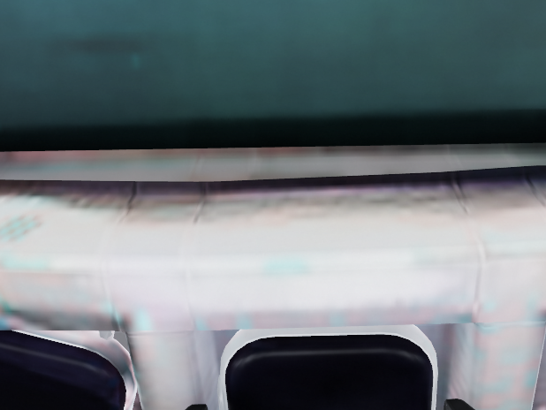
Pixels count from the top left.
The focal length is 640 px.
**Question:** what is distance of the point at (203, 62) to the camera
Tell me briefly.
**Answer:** About 14.4 cm from the camera.

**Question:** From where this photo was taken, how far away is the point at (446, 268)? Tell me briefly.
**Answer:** Maybe 9.5 cm.

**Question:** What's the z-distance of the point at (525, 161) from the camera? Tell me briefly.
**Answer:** Close to 14.0 cm.

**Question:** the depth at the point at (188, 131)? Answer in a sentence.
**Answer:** It's about 15.0 cm away.

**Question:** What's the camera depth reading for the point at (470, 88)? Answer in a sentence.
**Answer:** It's roughly 14.3 cm from the lens.

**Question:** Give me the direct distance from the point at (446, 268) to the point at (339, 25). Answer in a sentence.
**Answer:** That's roughly 6.6 cm.

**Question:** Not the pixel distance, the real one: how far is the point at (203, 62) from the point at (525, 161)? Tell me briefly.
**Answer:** 7.4 cm

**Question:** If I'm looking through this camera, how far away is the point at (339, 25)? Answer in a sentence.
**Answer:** The depth is 13.9 cm.

